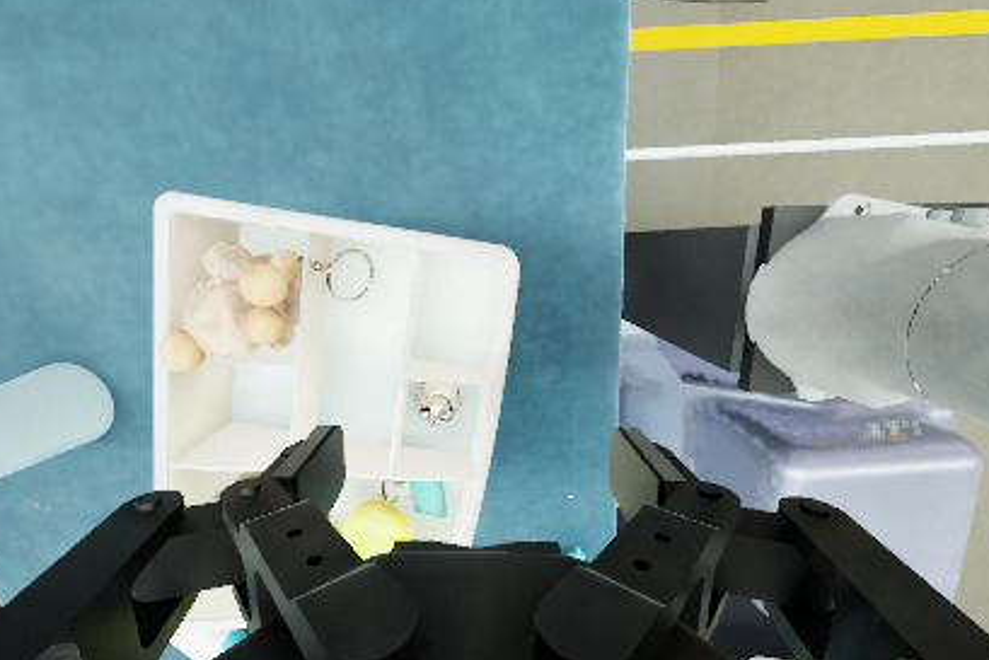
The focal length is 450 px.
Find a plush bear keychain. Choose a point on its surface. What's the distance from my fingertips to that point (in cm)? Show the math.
Where the fingertips would meet: pixel (476, 448), depth ≈ 15.1 cm
Plush bear keychain: pixel (264, 286), depth ≈ 18.2 cm
Ahead = object depth - fingertip depth = 18.2 - 15.1 = 3.1 cm
Right of the fingertips ≈ -8.4 cm
Down from the fingertips ≈ -5.8 cm
Distance = sqrt(ahead^2 + right^2 + down^2) = sqrt(3.1^2 + (-8.4)^2 + (-5.8)^2) = 10.7 cm
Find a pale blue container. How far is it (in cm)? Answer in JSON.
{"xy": [51, 409], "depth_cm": 39.5}
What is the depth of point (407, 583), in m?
0.073
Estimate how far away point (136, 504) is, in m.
0.092
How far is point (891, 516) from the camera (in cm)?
44.9
